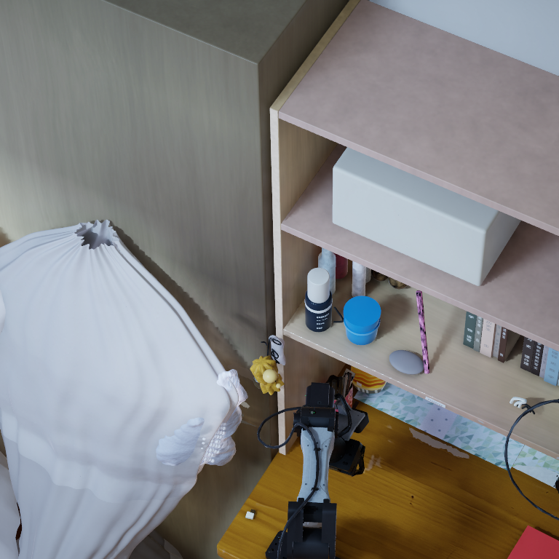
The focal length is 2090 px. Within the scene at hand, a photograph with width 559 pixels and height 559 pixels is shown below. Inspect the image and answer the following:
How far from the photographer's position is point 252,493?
4407 mm

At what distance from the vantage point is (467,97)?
11.706 ft

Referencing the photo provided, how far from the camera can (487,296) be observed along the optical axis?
370.5cm

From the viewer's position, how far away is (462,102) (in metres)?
3.560

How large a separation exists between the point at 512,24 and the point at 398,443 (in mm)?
1212

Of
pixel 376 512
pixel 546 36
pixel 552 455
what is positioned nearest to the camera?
pixel 546 36

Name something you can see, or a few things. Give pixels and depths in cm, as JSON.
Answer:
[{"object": "cosmetic container", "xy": [314, 305], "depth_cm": 400.2}, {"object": "blue tub", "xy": [358, 317], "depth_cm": 400.2}, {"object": "book", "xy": [469, 318], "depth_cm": 397.3}]

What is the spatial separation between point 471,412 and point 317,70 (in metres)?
0.765

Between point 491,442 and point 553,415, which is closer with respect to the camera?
point 553,415

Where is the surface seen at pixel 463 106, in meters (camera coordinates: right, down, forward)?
(0.312, -0.293, 3.556)

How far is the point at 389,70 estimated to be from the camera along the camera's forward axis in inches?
141.99

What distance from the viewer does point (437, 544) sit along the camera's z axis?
170.42 inches

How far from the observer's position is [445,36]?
365.2 centimetres

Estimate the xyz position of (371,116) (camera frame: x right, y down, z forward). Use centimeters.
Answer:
(15.6, -27.7, 354.6)

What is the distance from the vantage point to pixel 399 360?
4015 mm

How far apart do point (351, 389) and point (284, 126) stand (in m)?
0.995

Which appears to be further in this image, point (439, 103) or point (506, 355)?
point (506, 355)

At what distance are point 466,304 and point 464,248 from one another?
0.108m
